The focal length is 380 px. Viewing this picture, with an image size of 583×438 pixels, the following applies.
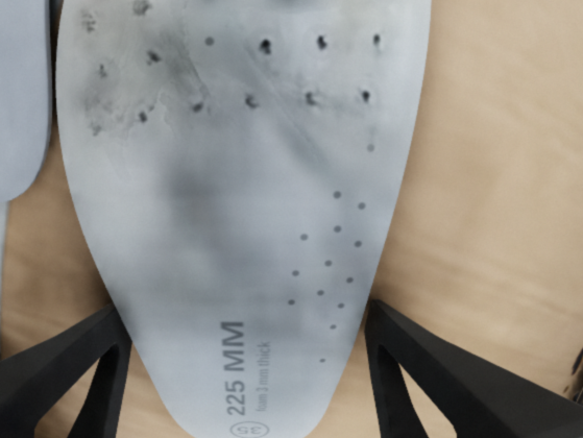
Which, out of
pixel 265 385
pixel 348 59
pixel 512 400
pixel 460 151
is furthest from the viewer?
pixel 265 385

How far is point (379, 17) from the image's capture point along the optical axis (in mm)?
73

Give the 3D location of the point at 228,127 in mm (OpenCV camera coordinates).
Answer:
(-13, -20, 81)

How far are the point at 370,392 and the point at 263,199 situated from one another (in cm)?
9.8

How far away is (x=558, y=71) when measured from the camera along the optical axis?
88 mm

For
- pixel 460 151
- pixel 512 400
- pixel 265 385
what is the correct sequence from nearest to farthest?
pixel 512 400 < pixel 460 151 < pixel 265 385

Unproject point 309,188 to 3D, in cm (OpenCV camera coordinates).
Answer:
(0.4, -0.7, 8.9)

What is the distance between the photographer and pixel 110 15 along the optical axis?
6.8 cm

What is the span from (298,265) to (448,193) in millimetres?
47

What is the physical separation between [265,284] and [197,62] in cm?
5.8

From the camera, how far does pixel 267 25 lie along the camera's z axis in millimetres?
73

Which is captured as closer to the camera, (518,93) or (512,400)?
(512,400)

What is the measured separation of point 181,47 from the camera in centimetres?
7.3

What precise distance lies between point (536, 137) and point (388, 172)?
0.05 metres

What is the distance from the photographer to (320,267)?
0.10 metres

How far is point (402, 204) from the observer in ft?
0.34

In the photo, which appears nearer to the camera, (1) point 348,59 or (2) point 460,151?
(1) point 348,59

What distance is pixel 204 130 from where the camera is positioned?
81mm

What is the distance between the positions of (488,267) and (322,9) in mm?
94

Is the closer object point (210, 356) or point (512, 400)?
point (512, 400)

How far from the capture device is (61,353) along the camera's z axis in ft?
0.23

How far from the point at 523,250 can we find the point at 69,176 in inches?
5.44

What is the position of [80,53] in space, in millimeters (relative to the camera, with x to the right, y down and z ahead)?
(-45, -37, 70)
